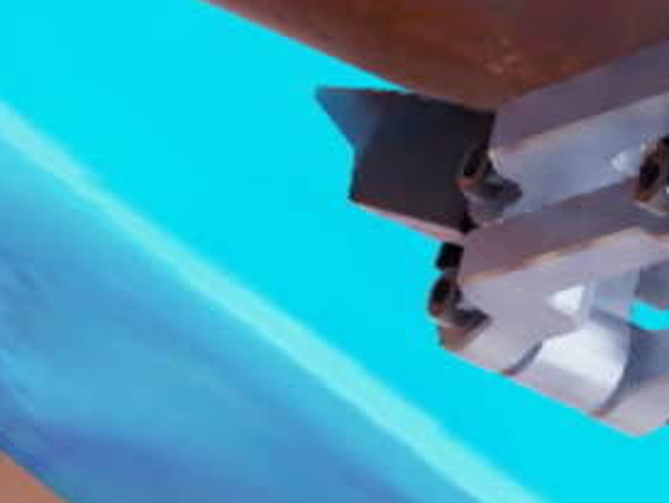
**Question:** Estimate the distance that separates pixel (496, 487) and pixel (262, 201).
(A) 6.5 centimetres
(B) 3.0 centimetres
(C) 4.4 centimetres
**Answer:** C

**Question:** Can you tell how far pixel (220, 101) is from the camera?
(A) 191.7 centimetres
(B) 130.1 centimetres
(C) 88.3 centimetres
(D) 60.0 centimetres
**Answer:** D

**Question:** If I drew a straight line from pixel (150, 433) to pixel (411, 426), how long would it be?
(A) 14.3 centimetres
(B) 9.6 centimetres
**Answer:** B

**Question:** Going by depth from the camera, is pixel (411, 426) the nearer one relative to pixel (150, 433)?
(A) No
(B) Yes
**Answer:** B

